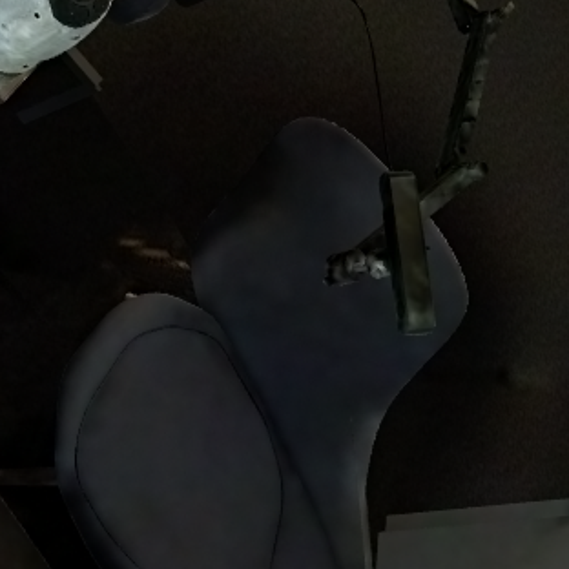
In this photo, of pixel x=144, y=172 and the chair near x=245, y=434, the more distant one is pixel x=144, y=172.
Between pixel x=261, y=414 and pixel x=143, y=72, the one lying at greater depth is pixel x=143, y=72.
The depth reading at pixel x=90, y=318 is 3.34m.
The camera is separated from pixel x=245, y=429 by 2.93m.
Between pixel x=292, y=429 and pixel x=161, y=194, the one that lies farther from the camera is pixel x=161, y=194.
